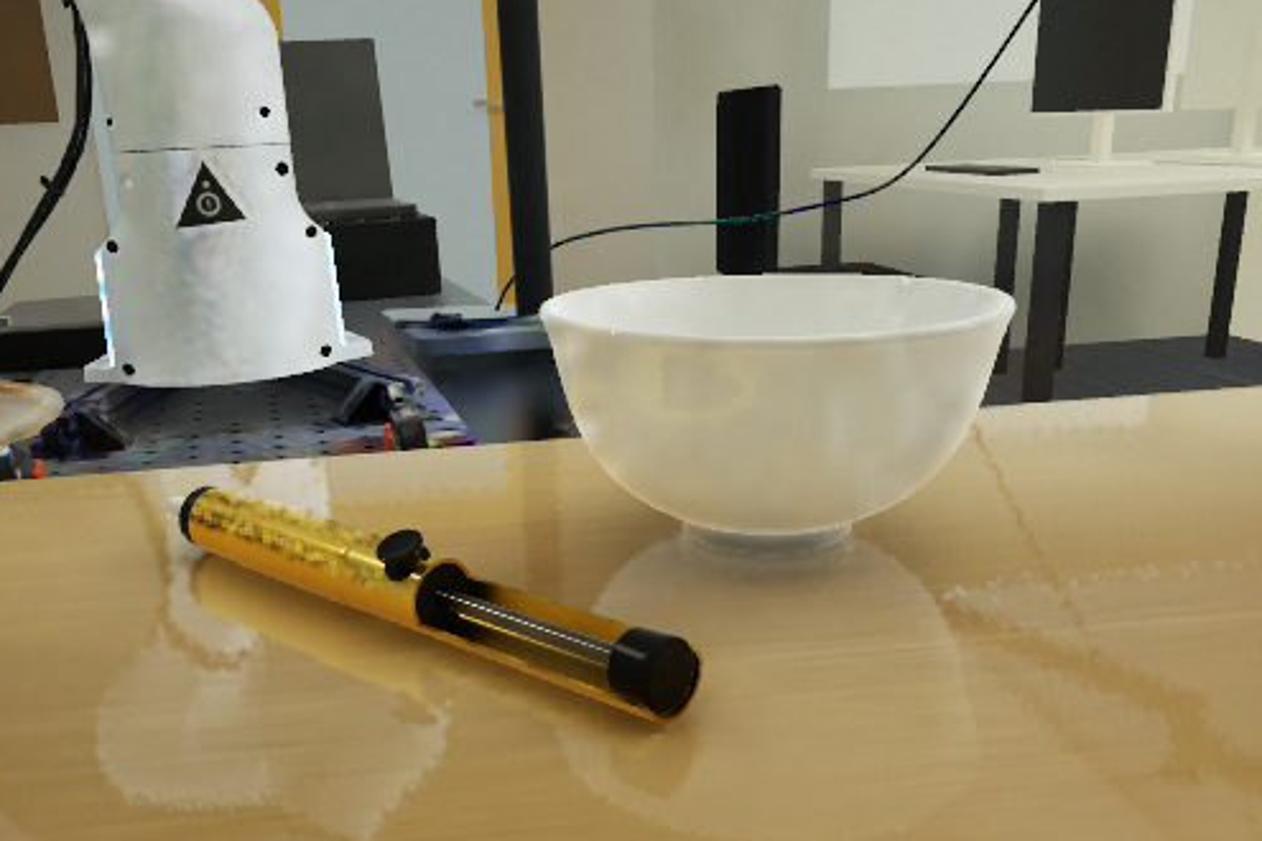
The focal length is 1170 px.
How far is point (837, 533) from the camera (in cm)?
32.6
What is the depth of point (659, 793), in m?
0.21
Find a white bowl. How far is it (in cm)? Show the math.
Position in the image: (674, 380)
Edge pixels: (571, 414), (975, 414)
Size in pixels = 975 - 571 = 404 px
Actual size ≈ 10.2 cm
Depth = focal length * actual size / size in pixels = 1170 * 10.2 / 404 = 29.5 cm
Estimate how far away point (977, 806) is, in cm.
20.2
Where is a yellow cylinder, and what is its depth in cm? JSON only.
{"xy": [577, 646], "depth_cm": 24.6}
